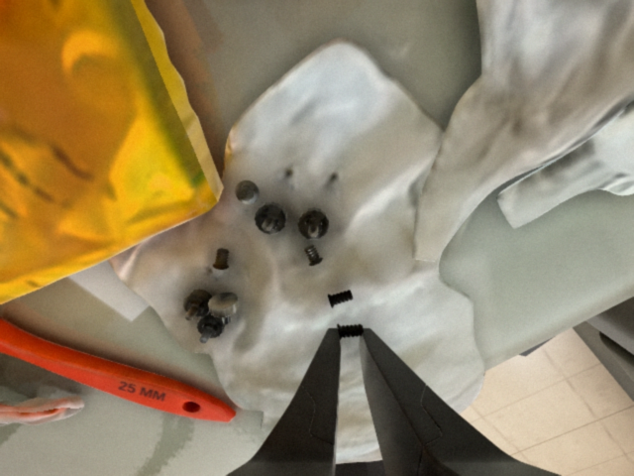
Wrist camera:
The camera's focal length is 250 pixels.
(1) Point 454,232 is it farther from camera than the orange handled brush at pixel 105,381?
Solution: no
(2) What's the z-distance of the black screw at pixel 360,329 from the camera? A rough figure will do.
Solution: It's about 10 cm away.
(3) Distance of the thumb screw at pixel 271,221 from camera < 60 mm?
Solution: no
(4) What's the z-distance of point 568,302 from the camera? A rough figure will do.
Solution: Roughly 12 cm from the viewpoint.
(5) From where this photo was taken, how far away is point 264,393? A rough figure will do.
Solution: Its depth is about 13 cm.
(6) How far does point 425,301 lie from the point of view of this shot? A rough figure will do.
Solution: About 11 cm.
